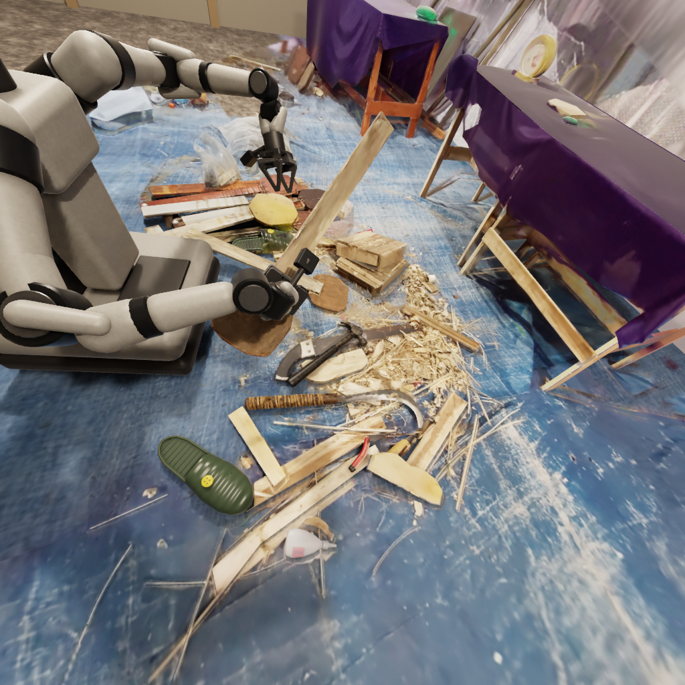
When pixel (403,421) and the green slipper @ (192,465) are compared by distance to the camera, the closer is the green slipper @ (192,465).
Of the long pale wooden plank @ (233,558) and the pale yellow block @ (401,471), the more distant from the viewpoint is the pale yellow block.
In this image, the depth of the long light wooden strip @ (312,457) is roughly 32 inches.
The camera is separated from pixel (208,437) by 32 inches.
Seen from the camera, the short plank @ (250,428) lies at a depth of 33 inches.
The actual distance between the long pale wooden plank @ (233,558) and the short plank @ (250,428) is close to 12 inches.
